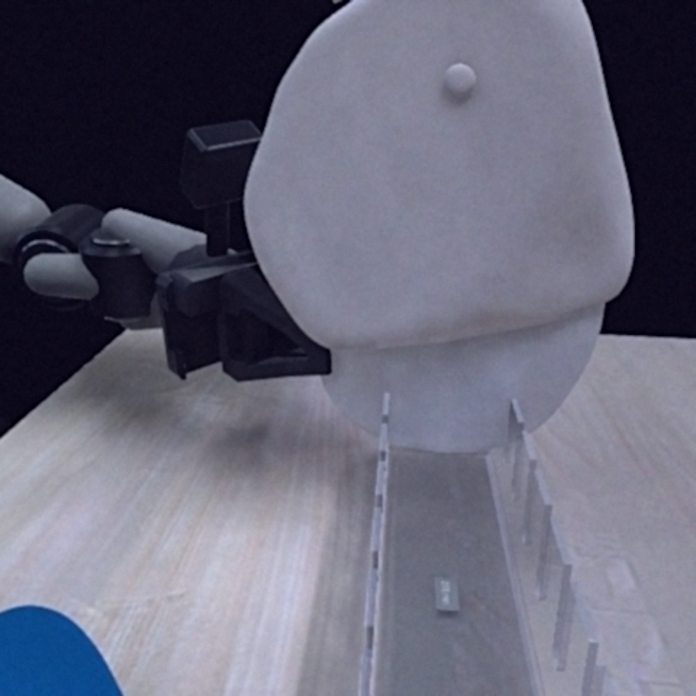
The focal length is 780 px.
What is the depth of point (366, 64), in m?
0.366
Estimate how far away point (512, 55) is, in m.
0.362
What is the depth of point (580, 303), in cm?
39.0
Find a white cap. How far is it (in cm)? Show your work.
Position in the image: (458, 138)
Endpoints: (247, 226), (633, 226)
Apparent size = 633 - 247 = 386 px
True size ≈ 19.5 cm
Depth = focal length * true size / apparent size = 780 * 19.5 / 386 = 39.4 cm
